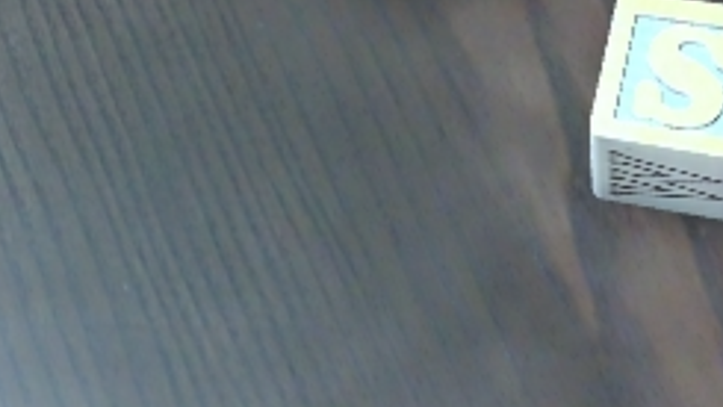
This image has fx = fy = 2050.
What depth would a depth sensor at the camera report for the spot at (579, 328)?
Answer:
38.8 cm
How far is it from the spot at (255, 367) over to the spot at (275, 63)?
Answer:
6.5 cm
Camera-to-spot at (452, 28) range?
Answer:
41.5 cm
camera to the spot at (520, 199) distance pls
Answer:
40.0 cm
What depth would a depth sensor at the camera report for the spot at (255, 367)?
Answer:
39.3 cm
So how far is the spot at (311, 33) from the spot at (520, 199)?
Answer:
5.6 cm
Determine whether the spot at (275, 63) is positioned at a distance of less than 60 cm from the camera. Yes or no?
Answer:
yes
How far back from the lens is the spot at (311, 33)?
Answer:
41.9 cm
